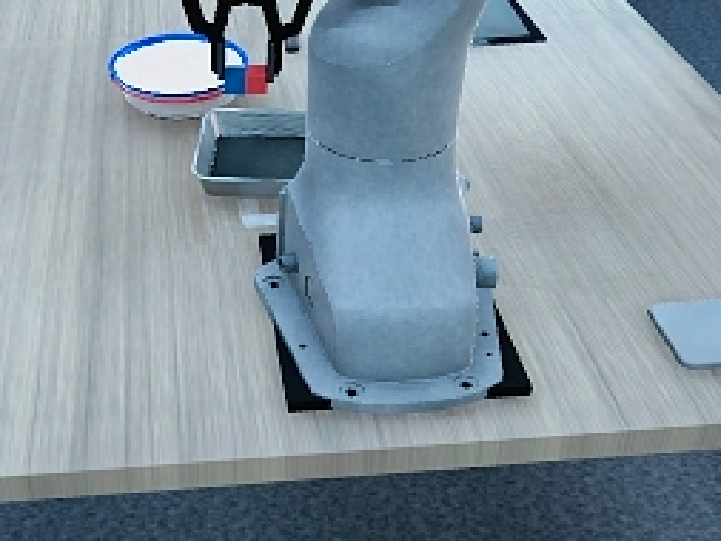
less depth (the white dish at (212,103) vs pixel (525,528)) - the white dish at (212,103)
nearest pick (pixel (451,163), the grey tray at (286,118)) - pixel (451,163)
larger camera distance pixel (172,66) or pixel (457,485) - pixel (457,485)
direct distance the grey tray at (286,118)–pixel (246,135) - 43 mm
